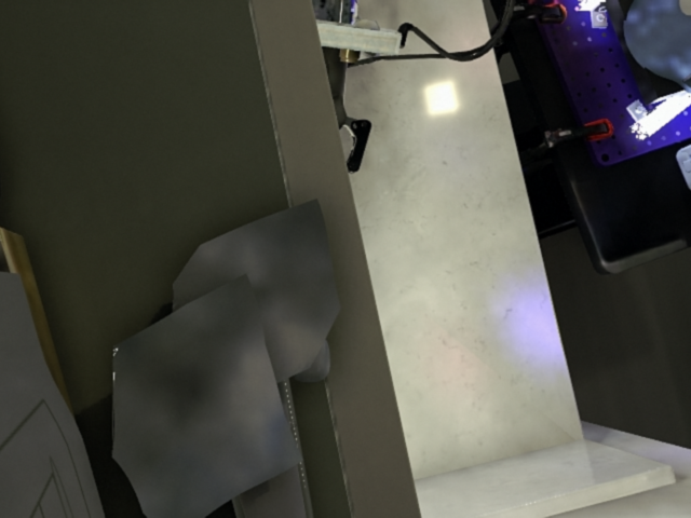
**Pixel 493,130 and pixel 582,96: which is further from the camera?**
Pixel 582,96.

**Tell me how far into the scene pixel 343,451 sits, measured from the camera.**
16.2 centimetres.

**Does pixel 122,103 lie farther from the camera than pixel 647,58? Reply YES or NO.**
NO.

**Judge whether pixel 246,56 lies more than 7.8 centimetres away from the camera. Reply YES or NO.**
YES.

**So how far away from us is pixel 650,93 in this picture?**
86.7 centimetres.

